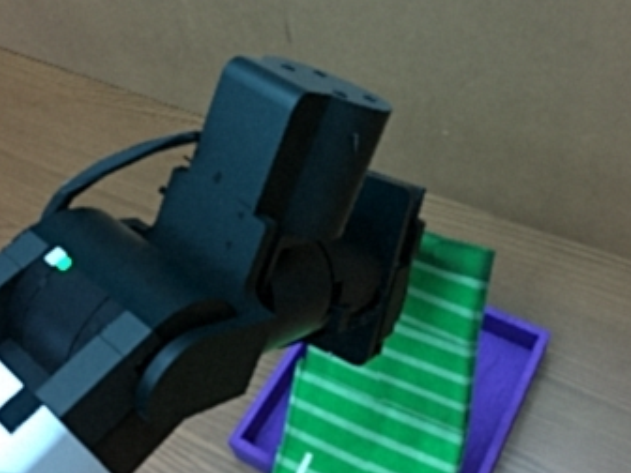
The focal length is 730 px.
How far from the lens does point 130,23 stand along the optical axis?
91.6cm

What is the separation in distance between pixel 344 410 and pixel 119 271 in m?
0.397

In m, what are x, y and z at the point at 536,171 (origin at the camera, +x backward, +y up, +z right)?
(-0.751, 0.068, 0.232)

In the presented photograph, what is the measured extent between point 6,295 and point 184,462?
497 mm

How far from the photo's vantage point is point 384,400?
58.5 cm

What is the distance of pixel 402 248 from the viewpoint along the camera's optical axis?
396 mm

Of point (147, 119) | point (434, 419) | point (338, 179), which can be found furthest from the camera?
point (147, 119)

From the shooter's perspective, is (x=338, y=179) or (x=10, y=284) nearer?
(x=10, y=284)

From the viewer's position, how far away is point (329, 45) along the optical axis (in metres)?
0.765

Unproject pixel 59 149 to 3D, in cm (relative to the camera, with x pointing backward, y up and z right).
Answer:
(-98.5, 11.7, -34.0)

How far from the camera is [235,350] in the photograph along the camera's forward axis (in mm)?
260

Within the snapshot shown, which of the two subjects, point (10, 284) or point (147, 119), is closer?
point (10, 284)

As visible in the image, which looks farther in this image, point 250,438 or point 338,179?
point 250,438

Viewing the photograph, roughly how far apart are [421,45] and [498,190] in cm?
19.7

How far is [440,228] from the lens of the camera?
0.836 m

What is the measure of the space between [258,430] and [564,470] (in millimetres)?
283

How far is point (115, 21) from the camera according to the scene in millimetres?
930

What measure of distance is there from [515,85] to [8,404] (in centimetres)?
57.0

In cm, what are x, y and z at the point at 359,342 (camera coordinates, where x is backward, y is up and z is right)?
(-39.4, -5.6, 2.4)

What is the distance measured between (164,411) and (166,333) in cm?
2.9

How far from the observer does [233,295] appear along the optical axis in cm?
27.4

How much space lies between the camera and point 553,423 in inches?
26.97

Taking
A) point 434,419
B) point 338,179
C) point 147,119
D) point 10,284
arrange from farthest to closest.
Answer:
point 147,119 → point 434,419 → point 338,179 → point 10,284
